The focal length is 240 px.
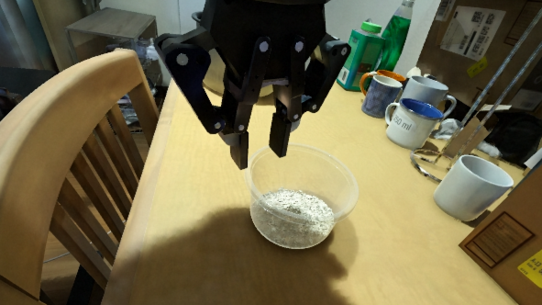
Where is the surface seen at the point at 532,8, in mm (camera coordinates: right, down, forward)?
(510, -278, 455)

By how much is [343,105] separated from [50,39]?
1.402m

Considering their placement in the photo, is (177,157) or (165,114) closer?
(177,157)

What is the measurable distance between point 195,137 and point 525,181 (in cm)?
47.4

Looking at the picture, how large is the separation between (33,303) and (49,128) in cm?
17.6

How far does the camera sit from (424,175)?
46.4 centimetres

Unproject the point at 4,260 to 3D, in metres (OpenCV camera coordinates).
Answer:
(-0.170, 0.070, 0.162)

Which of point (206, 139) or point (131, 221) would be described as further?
point (206, 139)

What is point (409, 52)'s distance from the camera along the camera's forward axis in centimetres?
102.4

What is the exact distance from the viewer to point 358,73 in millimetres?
770

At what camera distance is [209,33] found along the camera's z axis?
0.141 meters

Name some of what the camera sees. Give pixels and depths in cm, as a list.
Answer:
- clear bowl [311,167]: 35.1 cm
- green bottle [390,53]: 72.4 cm
- white mug [412,119]: 51.2 cm

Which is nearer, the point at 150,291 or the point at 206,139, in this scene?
the point at 150,291

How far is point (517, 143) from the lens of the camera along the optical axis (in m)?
0.551

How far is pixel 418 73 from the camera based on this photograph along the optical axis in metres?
0.756

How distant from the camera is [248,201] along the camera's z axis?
343 mm

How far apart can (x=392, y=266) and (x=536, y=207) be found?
171 millimetres

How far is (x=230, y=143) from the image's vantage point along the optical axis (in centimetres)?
19.0
